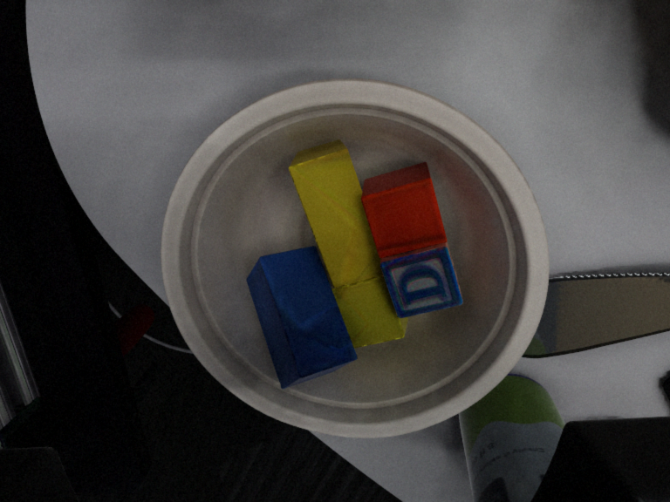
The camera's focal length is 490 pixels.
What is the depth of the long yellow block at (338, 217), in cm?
22.4
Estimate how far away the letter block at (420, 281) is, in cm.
21.0
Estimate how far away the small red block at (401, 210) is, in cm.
20.0
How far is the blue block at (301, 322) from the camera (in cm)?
22.1
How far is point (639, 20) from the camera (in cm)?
19.9
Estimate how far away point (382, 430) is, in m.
0.218
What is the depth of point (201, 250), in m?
0.213
